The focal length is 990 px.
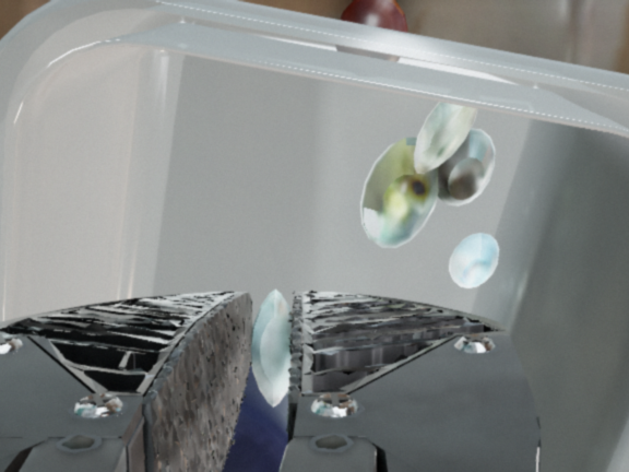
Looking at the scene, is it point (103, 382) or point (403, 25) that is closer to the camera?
point (103, 382)

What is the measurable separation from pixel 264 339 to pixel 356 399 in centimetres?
6.8

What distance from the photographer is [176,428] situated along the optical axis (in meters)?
0.11

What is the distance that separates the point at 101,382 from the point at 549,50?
0.12m

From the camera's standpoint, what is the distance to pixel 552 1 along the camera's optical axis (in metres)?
0.19

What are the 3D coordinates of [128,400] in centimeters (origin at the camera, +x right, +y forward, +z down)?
(-1.9, 10.0, 1.6)

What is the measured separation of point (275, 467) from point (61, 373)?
0.365 ft

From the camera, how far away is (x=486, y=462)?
3.33 inches

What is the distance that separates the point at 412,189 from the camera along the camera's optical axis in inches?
7.61

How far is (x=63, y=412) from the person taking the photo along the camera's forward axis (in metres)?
0.10

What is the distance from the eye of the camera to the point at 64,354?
0.12 metres

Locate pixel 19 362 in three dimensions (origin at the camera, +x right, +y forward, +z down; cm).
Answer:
(-3.3, 11.1, 1.4)

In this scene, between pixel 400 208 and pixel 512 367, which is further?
pixel 400 208

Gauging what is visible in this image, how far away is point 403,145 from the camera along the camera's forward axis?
19.4 centimetres

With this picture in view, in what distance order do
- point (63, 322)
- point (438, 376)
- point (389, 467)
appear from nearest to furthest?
point (389, 467), point (438, 376), point (63, 322)

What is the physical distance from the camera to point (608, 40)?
0.19m
